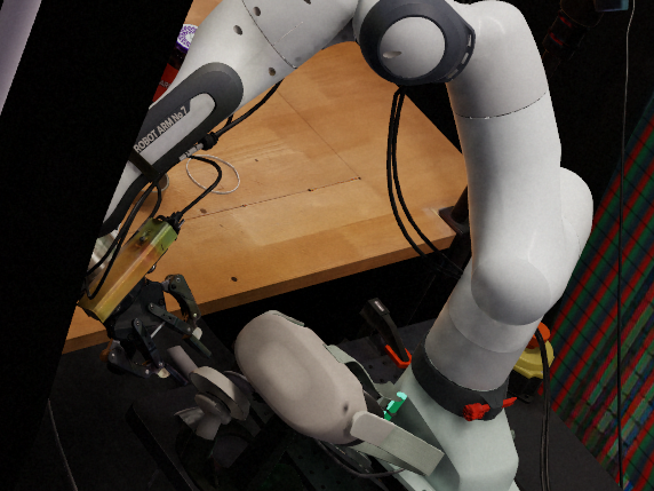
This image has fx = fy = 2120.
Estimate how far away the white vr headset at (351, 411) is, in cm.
254.8
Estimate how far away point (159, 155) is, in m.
2.302
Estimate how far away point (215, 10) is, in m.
2.336
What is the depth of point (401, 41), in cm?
224.7
